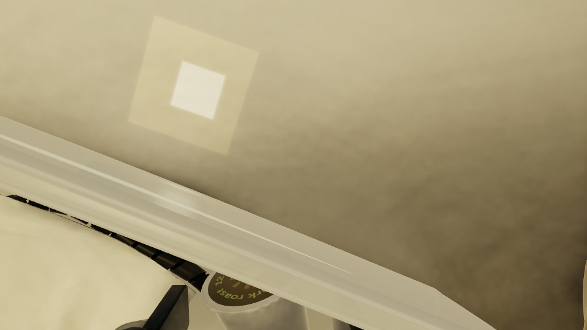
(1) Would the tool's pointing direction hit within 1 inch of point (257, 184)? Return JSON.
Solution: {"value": false}
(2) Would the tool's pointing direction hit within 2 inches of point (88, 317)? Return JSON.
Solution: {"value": false}
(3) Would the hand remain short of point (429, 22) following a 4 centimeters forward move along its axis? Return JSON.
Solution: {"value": false}
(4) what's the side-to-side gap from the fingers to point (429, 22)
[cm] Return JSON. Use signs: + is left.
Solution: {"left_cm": -8.2}
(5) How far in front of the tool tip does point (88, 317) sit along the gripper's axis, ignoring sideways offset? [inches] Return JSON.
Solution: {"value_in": 0.5}
